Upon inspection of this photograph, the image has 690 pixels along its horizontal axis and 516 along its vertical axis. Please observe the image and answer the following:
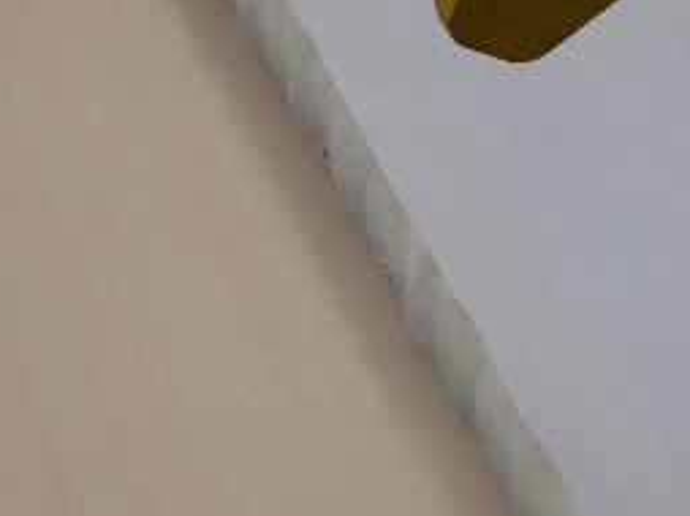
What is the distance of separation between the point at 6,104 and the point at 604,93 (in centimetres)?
9.3

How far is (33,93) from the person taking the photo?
80.9 centimetres

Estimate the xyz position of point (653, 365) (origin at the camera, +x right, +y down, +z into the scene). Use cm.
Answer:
(4.1, 1.4, 73.5)

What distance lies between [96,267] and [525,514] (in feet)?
0.26

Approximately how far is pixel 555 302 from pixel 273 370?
4.6cm

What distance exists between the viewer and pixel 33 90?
810mm

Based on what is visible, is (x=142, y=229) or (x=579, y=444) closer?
(x=579, y=444)

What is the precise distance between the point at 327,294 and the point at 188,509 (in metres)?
0.04

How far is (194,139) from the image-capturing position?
0.80m

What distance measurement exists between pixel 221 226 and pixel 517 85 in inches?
1.89

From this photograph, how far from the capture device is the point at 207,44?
32.11 inches

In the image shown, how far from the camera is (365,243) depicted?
78.5 centimetres

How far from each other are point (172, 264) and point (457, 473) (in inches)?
2.28

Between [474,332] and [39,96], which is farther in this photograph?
[39,96]

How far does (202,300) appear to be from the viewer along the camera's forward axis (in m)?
0.78

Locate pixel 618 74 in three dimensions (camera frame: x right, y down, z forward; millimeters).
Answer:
(38, -26, 776)

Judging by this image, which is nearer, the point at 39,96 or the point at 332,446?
the point at 332,446

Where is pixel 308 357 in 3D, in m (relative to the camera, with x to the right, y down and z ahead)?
(-0.005, 0.014, 0.769)

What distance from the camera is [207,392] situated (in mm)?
765

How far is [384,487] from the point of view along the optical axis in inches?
29.56

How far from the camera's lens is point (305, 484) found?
752mm
